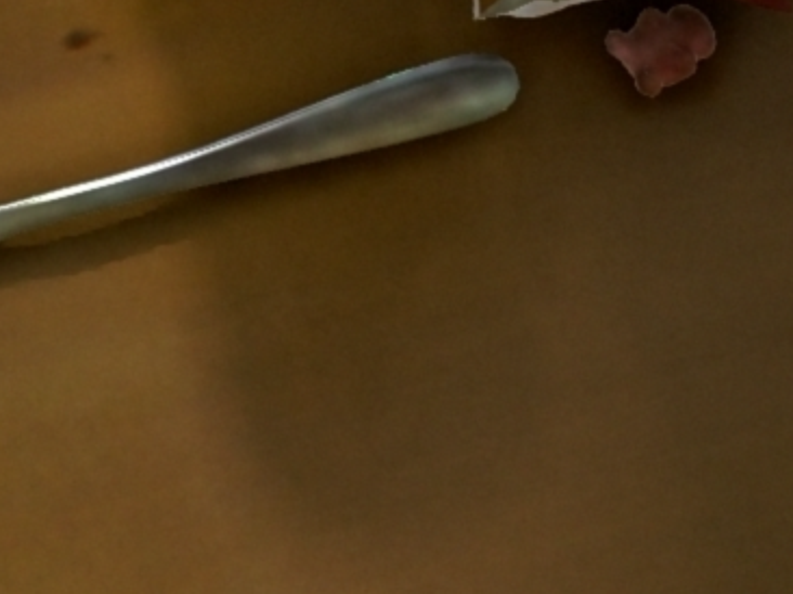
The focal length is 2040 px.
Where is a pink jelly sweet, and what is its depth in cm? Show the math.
Pixel: (672, 35)
Edge pixels: (626, 68), (706, 18)
Span in pixels = √((706 - 626)² + (68 - 18)²) = 94 px
Actual span ≈ 1.9 cm
Distance = focal length · actual span / span in pixels = 2040 · 1.9 / 94 = 41.2 cm
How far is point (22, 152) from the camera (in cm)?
40.7
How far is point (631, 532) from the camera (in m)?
0.389
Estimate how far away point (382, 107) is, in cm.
40.6
